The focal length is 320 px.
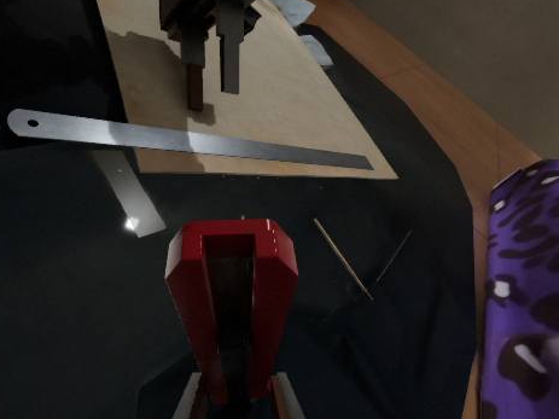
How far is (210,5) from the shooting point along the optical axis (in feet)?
1.005

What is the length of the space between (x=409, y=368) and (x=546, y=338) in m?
0.138

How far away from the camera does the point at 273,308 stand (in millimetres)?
81

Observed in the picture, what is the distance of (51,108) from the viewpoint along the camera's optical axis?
0.251 metres

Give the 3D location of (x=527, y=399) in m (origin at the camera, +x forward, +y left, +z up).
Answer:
(0.299, -0.203, -0.158)

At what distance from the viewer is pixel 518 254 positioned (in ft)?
1.634

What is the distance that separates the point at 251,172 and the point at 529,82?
1.649 metres

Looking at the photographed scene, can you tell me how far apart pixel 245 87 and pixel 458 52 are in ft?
4.956

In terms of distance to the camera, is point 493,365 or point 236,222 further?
point 493,365

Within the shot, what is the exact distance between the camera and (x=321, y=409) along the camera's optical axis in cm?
21.9

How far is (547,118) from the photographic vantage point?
152.0 cm

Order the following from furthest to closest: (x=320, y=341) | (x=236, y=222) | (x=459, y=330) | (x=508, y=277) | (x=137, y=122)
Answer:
(x=508, y=277)
(x=459, y=330)
(x=137, y=122)
(x=320, y=341)
(x=236, y=222)

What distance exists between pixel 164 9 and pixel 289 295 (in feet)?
1.211

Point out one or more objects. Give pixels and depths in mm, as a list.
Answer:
- red utility knife [245, 320]: 97 mm
- silver metal ruler [232, 145]: 340 mm

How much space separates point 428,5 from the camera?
1546 mm

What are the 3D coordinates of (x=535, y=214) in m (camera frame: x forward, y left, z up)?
(0.559, -0.392, -0.007)

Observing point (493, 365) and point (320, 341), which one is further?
point (493, 365)

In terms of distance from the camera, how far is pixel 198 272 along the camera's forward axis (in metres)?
0.065
